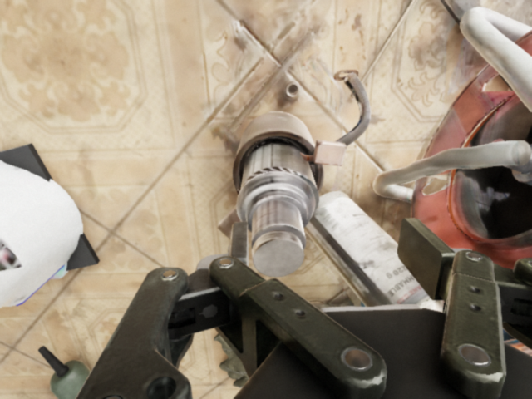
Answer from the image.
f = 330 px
In the direction the gripper is pointing, how far off is the spot at pixel (435, 74)? Give it in metres.
Answer:
0.212
What horizontal-and-vertical displacement aligns the gripper with the spot at pixel (489, 32)? Give it in metres.
Answer:
0.150 right / 0.108 up
Should the gripper go up or down in the onboard camera view so it's aimed squarely at the spot at pixel (401, 54)?
Answer:
up
Along the approach direction, how far is the grey armature near (273, 211) past the fingertips? Give it in metres.
Answer:
0.035
What planar move lines the claw up with the spot at pixel (435, 74), no forward motion? Give it in metres.
Answer:
0.160 right / 0.079 up
Compute the distance along the gripper's forward axis from the finger tips to the spot at pixel (401, 54). Give it in metres.
Answer:
0.211
Is the arm lined up on the grey armature near (273, 211), give or take 0.05 metres?
Answer:
Yes
Would moving the gripper 0.2 metres in its pointing direction leave it still before the spot at pixel (489, 32)?
Answer:
No
